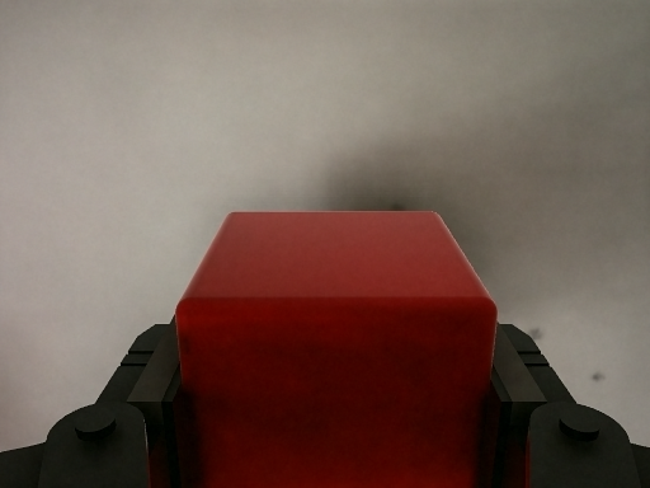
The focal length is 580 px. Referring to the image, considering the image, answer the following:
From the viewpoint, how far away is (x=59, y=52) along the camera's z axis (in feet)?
0.456

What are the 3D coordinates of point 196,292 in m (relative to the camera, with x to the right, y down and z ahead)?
(-0.019, 0.007, 0.084)

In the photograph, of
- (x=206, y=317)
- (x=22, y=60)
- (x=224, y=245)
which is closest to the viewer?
(x=206, y=317)

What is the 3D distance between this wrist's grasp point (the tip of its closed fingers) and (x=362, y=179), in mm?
51

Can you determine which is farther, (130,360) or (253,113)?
(253,113)

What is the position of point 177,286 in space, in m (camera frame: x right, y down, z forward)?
(-0.041, 0.012, 0.160)

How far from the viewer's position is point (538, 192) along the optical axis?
15.1 centimetres

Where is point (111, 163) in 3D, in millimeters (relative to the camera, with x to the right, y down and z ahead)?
(-55, -21, 148)

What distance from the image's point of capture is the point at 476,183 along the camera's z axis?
150 millimetres

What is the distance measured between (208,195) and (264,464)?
8.0 centimetres

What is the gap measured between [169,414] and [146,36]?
0.310 ft

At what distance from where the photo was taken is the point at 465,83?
141 millimetres

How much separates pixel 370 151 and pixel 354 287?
0.226ft

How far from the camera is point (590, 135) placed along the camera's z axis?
146mm

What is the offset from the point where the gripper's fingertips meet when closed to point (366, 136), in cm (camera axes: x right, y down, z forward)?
(0.9, -4.9, 2.9)

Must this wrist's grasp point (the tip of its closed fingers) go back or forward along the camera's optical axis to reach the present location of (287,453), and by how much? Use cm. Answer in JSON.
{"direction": "back", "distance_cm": 2.7}

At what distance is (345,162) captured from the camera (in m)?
0.148

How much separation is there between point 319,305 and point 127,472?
32mm

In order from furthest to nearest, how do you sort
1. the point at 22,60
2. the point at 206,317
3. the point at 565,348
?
the point at 565,348 > the point at 22,60 > the point at 206,317

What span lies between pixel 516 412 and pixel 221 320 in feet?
0.145

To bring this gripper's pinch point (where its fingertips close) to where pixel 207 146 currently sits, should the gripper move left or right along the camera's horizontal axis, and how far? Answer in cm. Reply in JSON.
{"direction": "left", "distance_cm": 3.2}

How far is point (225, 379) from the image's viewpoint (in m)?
0.085

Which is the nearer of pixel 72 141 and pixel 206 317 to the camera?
pixel 206 317

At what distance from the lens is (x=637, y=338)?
166 millimetres

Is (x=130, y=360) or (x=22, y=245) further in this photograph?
(x=22, y=245)

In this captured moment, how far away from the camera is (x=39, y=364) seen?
169mm

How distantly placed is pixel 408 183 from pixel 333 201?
0.020 meters
